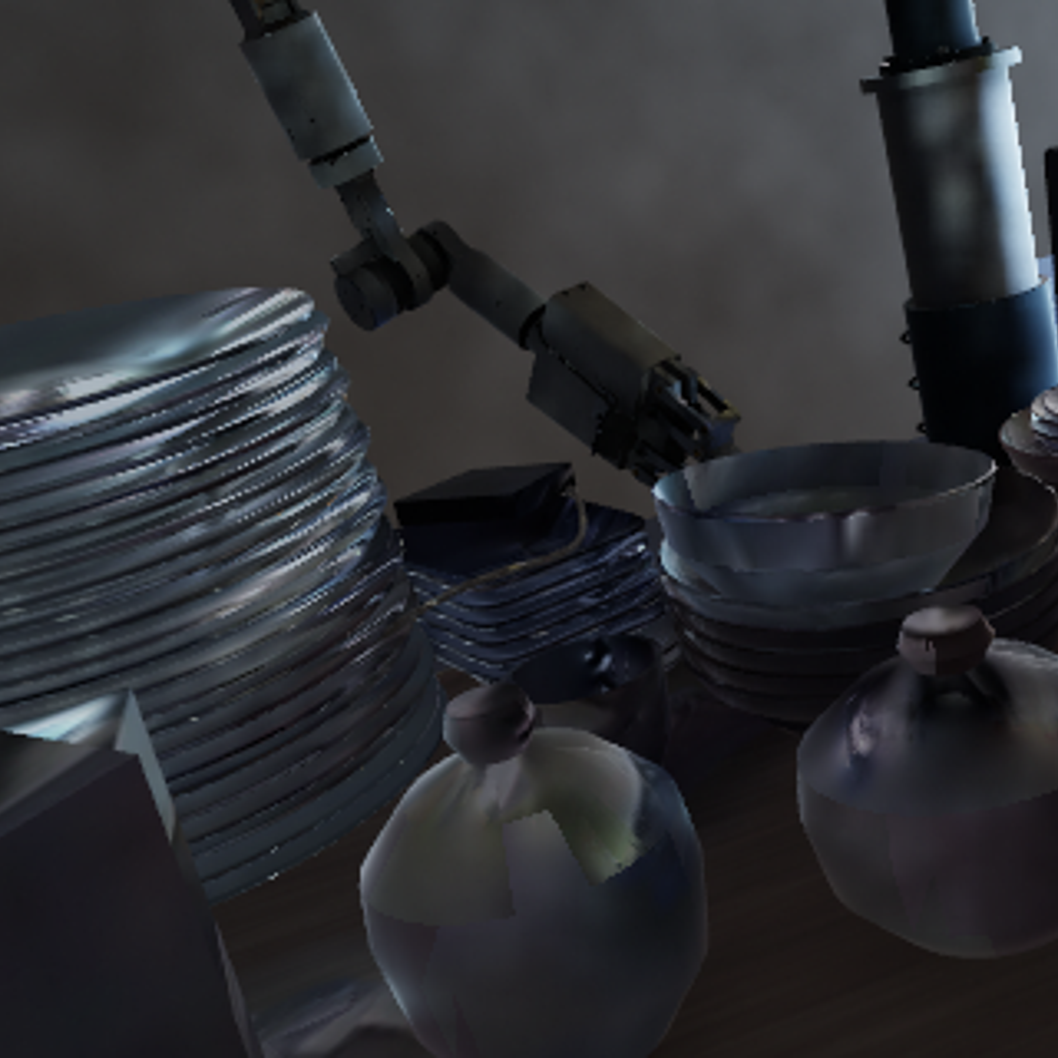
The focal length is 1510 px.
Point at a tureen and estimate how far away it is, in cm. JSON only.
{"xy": [1033, 828], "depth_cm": 55.0}
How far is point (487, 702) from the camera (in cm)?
56.0
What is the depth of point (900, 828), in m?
0.56
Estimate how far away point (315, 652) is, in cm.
73.7
